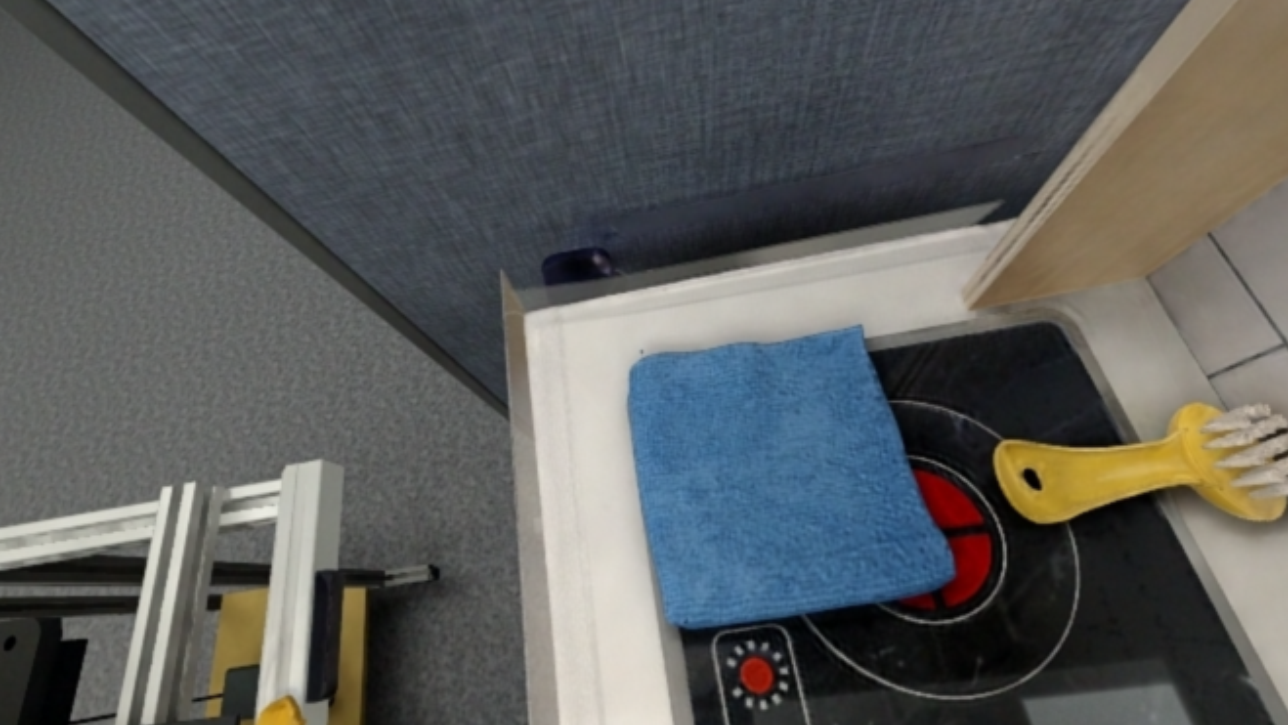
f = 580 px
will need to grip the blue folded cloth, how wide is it 108 millimeters
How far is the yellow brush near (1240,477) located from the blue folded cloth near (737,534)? 174 millimeters
